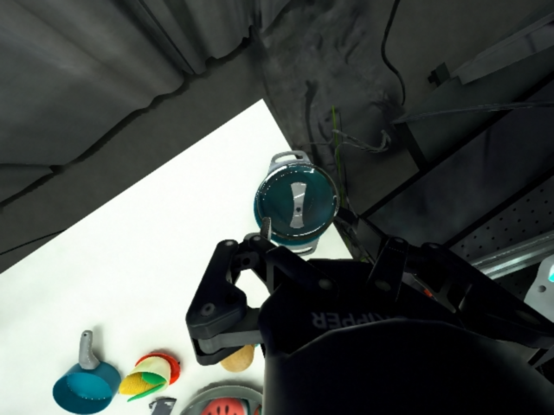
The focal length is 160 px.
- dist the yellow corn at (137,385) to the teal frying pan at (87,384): 7.0 in.
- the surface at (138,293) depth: 12.7 in.
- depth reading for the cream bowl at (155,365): 12.7 in.
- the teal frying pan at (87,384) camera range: 14.1 in.
